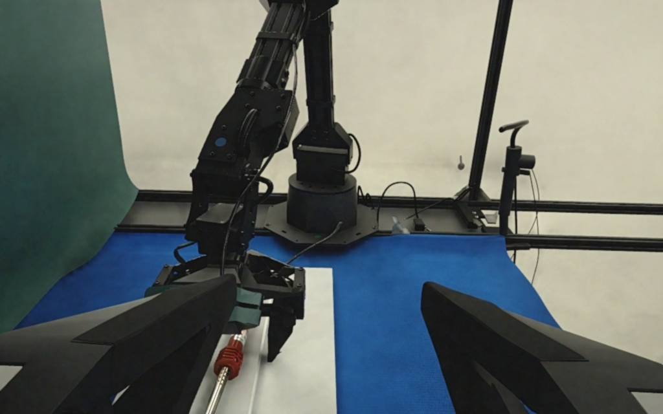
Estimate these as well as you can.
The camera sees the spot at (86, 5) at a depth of 768 mm.
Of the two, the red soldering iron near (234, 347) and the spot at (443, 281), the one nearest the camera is the red soldering iron near (234, 347).
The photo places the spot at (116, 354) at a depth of 88 mm.
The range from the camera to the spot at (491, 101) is 889 mm.
